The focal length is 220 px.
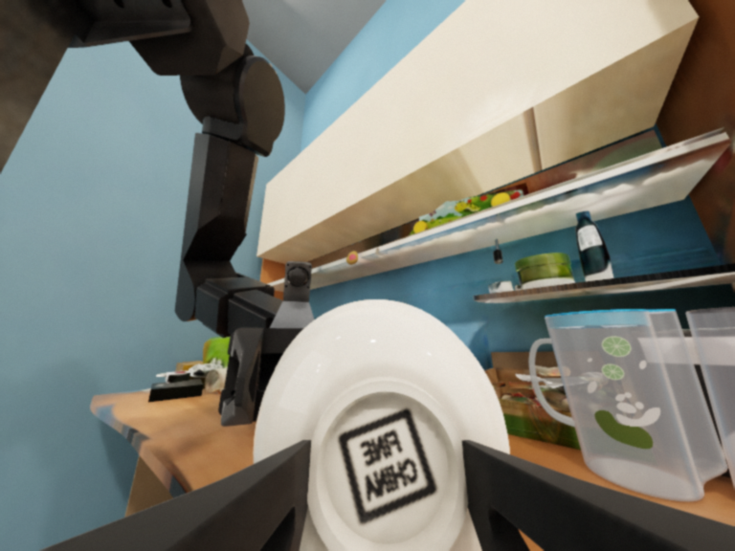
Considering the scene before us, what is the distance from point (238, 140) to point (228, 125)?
2.5 cm

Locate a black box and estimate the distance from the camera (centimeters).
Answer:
(194, 389), 71.9 centimeters

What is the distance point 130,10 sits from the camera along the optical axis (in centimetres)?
24.1

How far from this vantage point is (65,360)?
2.492ft

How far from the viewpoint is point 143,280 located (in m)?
0.940

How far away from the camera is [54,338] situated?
0.751 metres

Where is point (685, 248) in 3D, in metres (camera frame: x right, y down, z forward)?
(0.654, -0.056, 0.462)

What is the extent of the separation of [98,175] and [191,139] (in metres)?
0.454

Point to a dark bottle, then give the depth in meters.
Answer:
[590, 249], 0.453 meters

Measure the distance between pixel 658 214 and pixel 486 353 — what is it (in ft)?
1.616

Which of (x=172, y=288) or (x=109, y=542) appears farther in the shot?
(x=172, y=288)

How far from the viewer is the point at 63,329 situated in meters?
0.768

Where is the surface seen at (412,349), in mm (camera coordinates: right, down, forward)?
(16, 27, 81)

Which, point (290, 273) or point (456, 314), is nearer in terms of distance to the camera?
point (290, 273)

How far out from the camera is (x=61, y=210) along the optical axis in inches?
32.02

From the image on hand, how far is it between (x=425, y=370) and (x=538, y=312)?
68.0 centimetres

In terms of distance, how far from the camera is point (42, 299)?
74.8cm

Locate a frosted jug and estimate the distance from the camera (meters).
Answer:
(645, 391), 0.256 meters

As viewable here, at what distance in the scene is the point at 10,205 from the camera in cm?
73.5

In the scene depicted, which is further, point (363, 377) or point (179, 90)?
point (179, 90)
